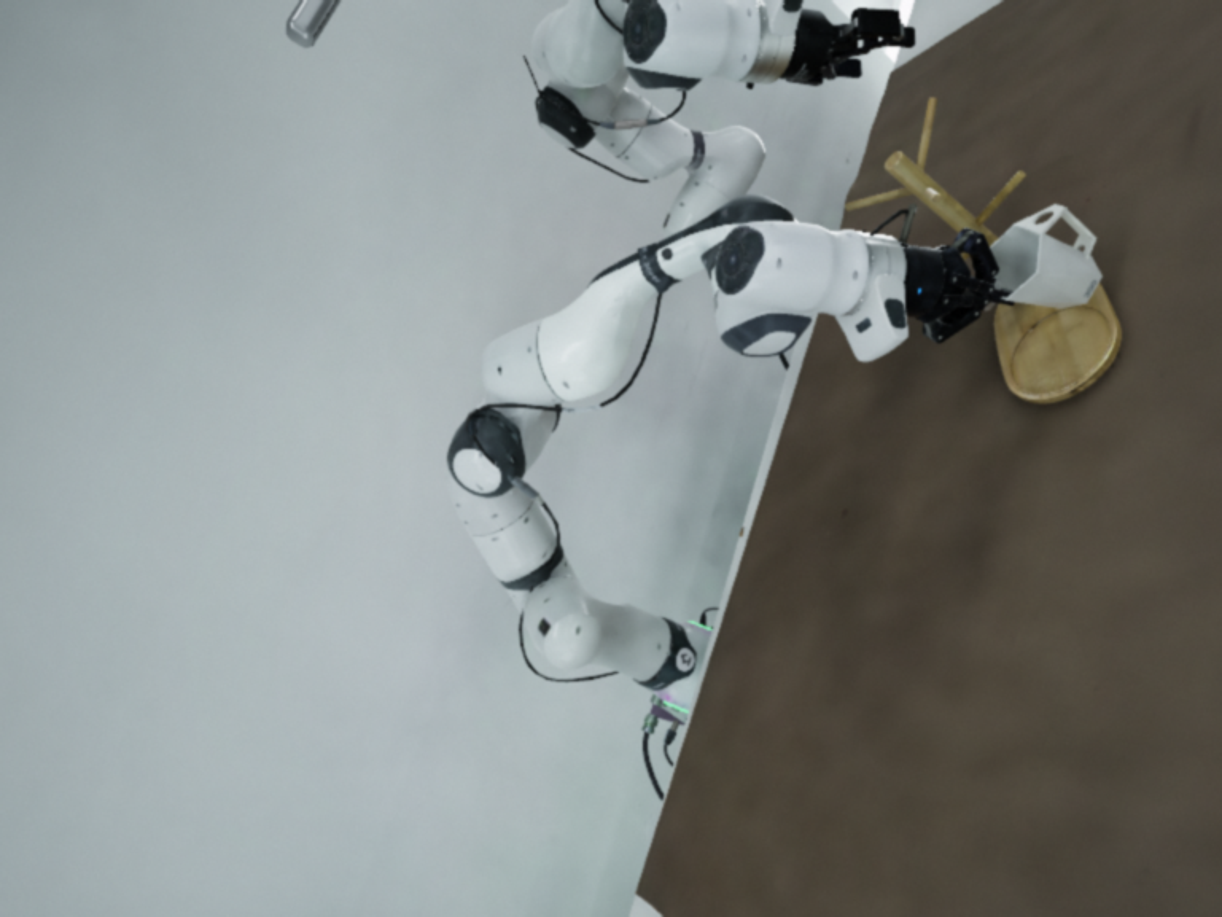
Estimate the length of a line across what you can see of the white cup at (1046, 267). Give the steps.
Actual size ≈ 10.9 cm
Opposite edges: (1037, 212), (1053, 307)
Size in the image = √((1053 - 1037)² + (307 - 212)²) = 96 px
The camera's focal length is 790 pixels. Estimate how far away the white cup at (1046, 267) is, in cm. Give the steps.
Depth = focal length × actual size / size in the image = 790 × 10.9 / 96 = 89.7 cm
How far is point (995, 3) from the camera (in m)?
1.419
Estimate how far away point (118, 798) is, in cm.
134.1
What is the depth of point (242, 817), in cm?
143.1
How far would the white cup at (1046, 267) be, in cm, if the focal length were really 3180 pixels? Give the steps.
Depth = focal length × actual size / size in the image = 3180 × 10.9 / 96 = 361.1 cm
